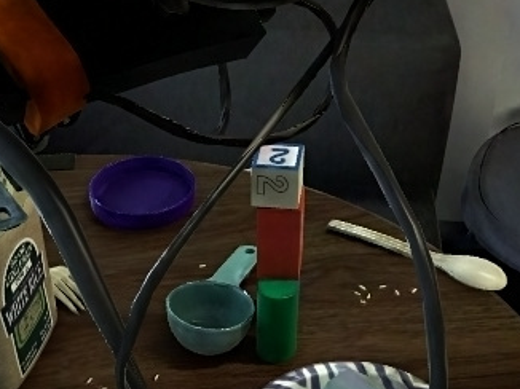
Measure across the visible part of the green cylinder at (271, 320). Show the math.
Actual size ≈ 2.7 cm
Endpoints: (257, 320), (296, 320)
Size in the image = 296 - 257 = 39 px
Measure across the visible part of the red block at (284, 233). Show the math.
Actual size ≈ 3.0 cm
Endpoints: (257, 233), (302, 233)
Size in the image = 302 - 257 = 45 px
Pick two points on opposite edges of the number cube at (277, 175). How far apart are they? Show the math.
Actual size ≈ 3.3 cm
Endpoints: (250, 174), (302, 176)
Size in the image = √((302 - 250)² + (176 - 174)²) = 52 px
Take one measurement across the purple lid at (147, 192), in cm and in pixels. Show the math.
Actual size ≈ 9.6 cm
Endpoints: (89, 192), (196, 192)
Size in the image = 196 - 89 = 107 px
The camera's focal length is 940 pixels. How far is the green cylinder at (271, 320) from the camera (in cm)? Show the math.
Depth = focal length · actual size / size in the image = 940 · 2.7 / 39 = 65.1 cm
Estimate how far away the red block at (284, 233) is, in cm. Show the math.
Depth = focal length · actual size / size in the image = 940 · 3.0 / 45 = 62.7 cm
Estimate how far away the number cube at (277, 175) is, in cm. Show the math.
Depth = focal length · actual size / size in the image = 940 · 3.3 / 52 = 59.7 cm
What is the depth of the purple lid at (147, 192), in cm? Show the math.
Depth = focal length · actual size / size in the image = 940 · 9.6 / 107 = 84.3 cm
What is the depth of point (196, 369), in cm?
67.0
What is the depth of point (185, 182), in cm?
85.2
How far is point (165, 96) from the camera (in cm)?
194.9
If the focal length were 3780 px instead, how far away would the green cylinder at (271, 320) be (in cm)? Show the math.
Depth = focal length · actual size / size in the image = 3780 · 2.7 / 39 = 261.7 cm
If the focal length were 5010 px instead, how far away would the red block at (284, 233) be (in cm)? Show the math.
Depth = focal length · actual size / size in the image = 5010 · 3.0 / 45 = 334.0 cm
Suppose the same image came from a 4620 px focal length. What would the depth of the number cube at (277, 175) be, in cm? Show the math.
Depth = focal length · actual size / size in the image = 4620 · 3.3 / 52 = 293.2 cm
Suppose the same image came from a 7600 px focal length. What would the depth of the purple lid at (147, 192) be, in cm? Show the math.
Depth = focal length · actual size / size in the image = 7600 · 9.6 / 107 = 681.9 cm
